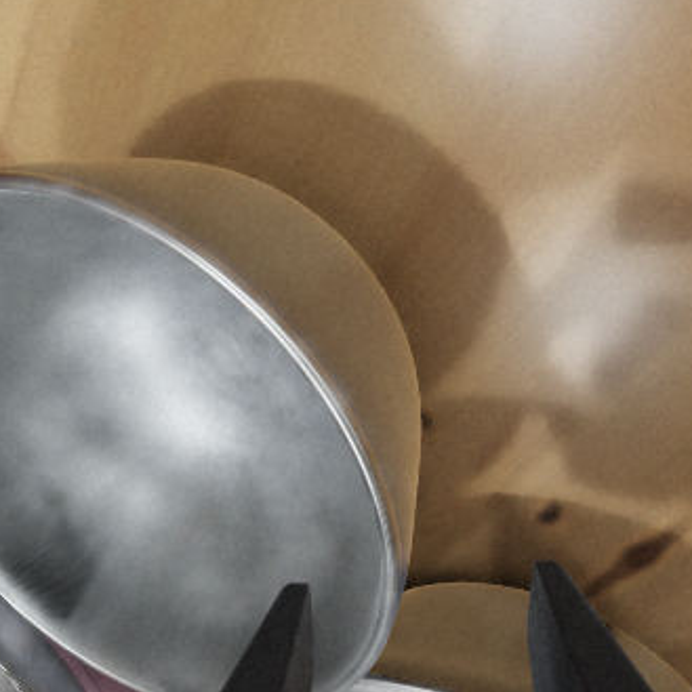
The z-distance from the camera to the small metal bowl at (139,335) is 17.1 centimetres.
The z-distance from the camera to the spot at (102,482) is 18.0 centimetres.
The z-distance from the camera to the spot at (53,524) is 17.5 centimetres.
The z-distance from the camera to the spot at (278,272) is 9.9 centimetres.
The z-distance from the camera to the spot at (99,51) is 15.3 centimetres.
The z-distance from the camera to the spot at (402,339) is 12.8 centimetres.
